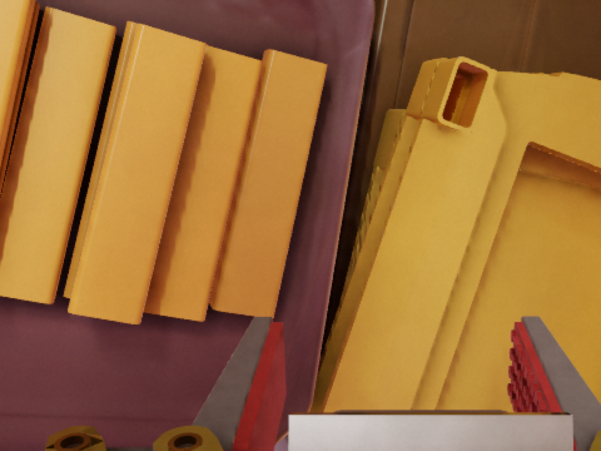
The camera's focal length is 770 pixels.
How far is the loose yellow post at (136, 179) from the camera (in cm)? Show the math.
Actual span ≈ 13.7 cm
Edge pixels: (103, 319), (172, 32)
Span in pixels = sqrt((172 - 103)^2 + (319 - 32)^2) = 295 px
Depth = focal length * actual span / span in pixels = 770 * 13.7 / 295 = 35.8 cm
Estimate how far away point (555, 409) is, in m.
0.15
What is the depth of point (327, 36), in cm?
41.4
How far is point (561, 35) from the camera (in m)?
0.52
